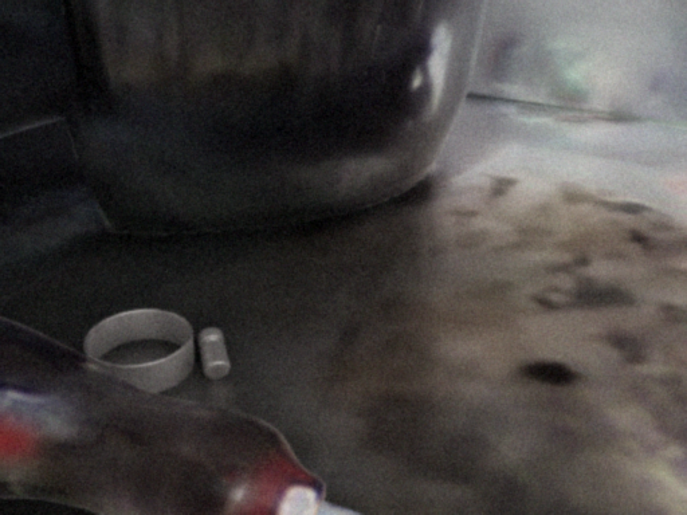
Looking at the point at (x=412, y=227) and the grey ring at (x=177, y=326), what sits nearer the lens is the grey ring at (x=177, y=326).
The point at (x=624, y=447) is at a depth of 5.6 inches.
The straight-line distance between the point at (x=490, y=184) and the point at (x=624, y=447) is 6.6 inches.
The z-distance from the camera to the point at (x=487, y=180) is 11.7 inches.
